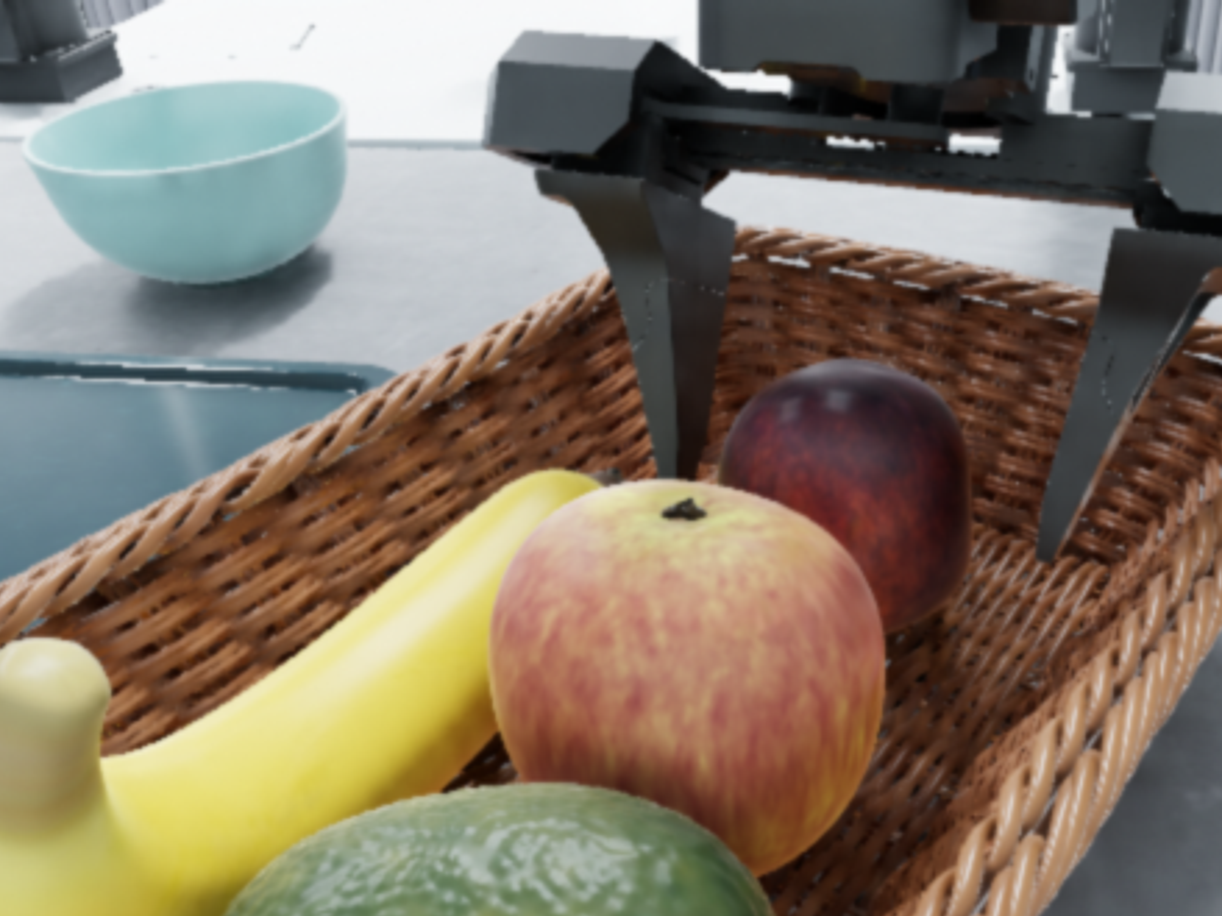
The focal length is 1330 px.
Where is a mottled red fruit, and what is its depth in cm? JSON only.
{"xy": [752, 703], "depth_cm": 21.3}
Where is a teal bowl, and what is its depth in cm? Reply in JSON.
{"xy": [274, 160], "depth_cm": 48.7}
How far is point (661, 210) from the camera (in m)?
0.297
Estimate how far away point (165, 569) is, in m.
0.274
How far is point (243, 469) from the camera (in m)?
0.288
